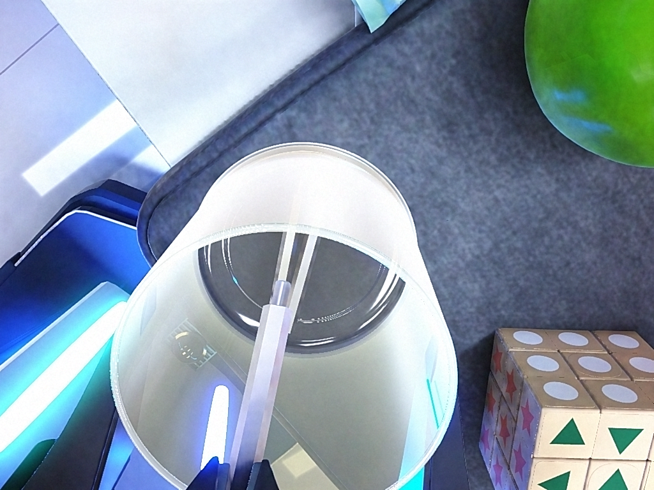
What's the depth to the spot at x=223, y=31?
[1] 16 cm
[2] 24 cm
[2]

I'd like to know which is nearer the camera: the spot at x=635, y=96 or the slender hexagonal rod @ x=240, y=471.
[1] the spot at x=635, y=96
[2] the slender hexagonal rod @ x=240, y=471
[2]

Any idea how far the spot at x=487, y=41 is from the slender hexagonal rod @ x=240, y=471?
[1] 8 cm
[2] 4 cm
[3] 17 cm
[3]

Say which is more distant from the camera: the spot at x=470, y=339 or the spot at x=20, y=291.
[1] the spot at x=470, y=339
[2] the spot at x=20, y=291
[2]

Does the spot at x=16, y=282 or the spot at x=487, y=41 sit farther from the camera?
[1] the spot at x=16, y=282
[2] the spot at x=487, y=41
[1]

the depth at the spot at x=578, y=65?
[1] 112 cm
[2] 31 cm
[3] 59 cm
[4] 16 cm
[4]

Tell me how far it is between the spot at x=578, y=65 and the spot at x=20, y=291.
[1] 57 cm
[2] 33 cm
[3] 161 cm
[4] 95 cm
[4]

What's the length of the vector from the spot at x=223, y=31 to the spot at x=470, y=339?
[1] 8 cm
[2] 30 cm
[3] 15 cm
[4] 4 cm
[3]

